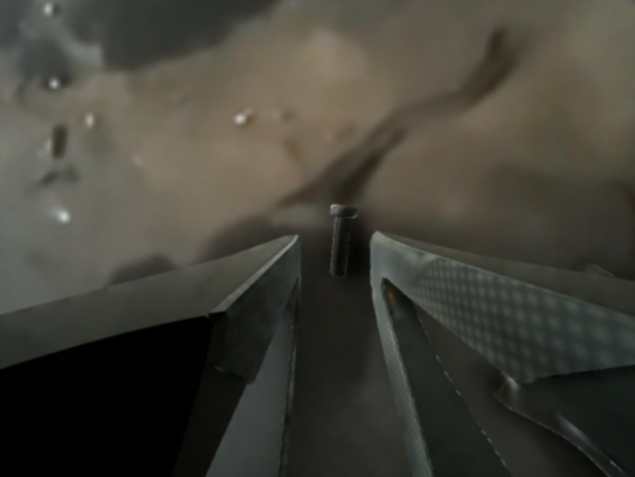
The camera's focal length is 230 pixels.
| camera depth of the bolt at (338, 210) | 7.5 cm |
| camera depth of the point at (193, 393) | 2.2 cm |
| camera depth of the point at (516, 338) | 2.3 cm |
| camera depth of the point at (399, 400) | 5.3 cm |
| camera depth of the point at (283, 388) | 4.8 cm |
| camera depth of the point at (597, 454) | 8.2 cm |
